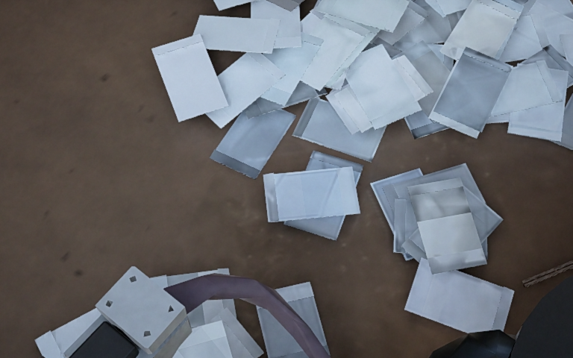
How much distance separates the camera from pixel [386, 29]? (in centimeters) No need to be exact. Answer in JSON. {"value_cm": 43}
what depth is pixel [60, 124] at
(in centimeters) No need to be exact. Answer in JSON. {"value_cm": 43}
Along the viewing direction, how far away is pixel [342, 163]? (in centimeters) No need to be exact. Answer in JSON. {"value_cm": 41}
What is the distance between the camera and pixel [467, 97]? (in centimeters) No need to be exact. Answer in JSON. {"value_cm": 42}
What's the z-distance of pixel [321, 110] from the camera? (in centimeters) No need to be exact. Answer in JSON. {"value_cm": 43}
